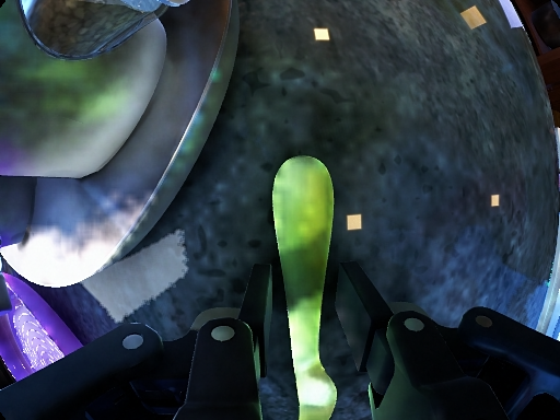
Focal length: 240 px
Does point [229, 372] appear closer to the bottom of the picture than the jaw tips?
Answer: Yes.
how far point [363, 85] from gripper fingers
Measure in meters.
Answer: I'd put it at 0.083 m.
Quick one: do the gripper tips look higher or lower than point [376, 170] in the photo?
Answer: In the photo, the gripper tips appear lower than point [376, 170].
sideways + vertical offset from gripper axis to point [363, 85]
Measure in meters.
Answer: To line the gripper up with point [363, 85] in its own frame, it should move 0.024 m to the right and 0.079 m up.
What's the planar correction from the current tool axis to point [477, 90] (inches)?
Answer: The alignment correction needed for point [477, 90] in the end effector's frame is 3.6 in to the right and 3.6 in up.
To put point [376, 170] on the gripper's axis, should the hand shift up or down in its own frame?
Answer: In the end effector's frame, pointing straight at point [376, 170] requires the gripper to move up.
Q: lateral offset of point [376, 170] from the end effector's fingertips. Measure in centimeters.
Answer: 2.8 cm to the right or so.
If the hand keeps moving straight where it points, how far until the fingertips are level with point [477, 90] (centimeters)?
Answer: About 1.0 cm, forward only.
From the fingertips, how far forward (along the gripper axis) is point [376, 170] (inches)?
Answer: 0.2 in.
